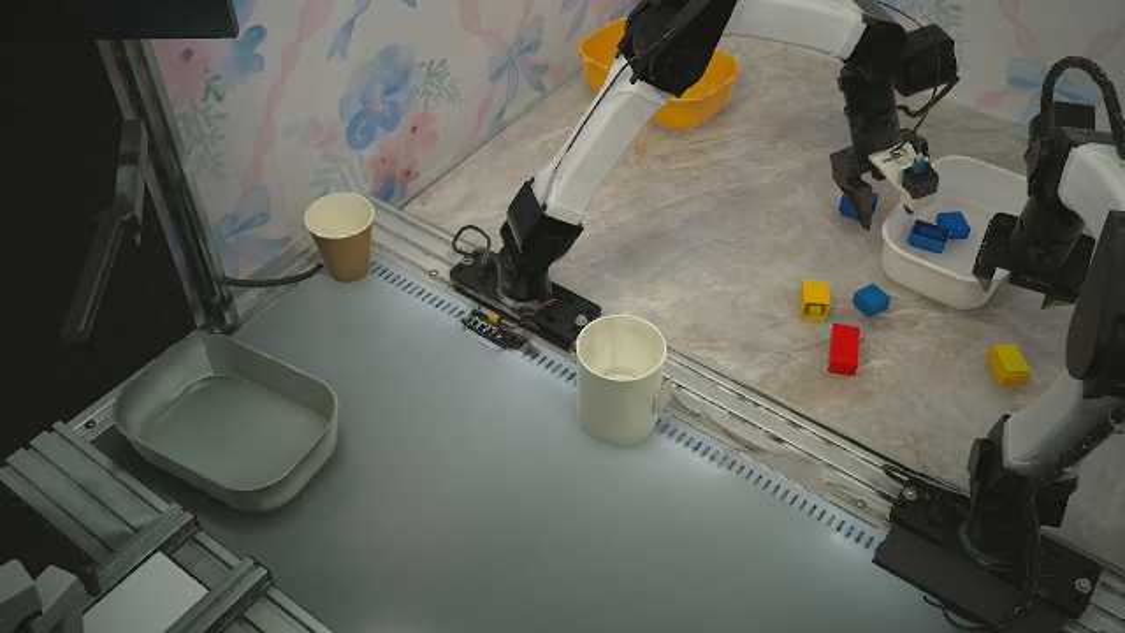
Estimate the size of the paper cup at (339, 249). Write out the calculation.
Physical size ≈ 11.3 cm
Edges: (339, 193), (339, 280)
Size in pixels = 280 - 193 = 87 px
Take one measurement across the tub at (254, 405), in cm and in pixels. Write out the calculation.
Physical size ≈ 16.9 cm
Edges: (191, 485), (263, 351)
Size in pixels = √((263 - 191)² + (485 - 351)²) = 152 px
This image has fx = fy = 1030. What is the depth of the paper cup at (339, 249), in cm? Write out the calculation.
Distance from the camera = focal length · physical size / size in pixels = 1030 · 11.3 / 87 = 133.8 cm
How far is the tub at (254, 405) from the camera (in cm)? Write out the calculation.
Distance from the camera = focal length · physical size / size in pixels = 1030 · 16.9 / 152 = 114.5 cm
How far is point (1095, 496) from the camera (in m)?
1.121
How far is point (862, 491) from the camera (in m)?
1.123
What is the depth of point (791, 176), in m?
1.513
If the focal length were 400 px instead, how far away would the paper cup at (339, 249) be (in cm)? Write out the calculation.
Distance from the camera = focal length · physical size / size in pixels = 400 · 11.3 / 87 = 52.0 cm
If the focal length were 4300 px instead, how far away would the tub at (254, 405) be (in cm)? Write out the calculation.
Distance from the camera = focal length · physical size / size in pixels = 4300 · 16.9 / 152 = 478.1 cm
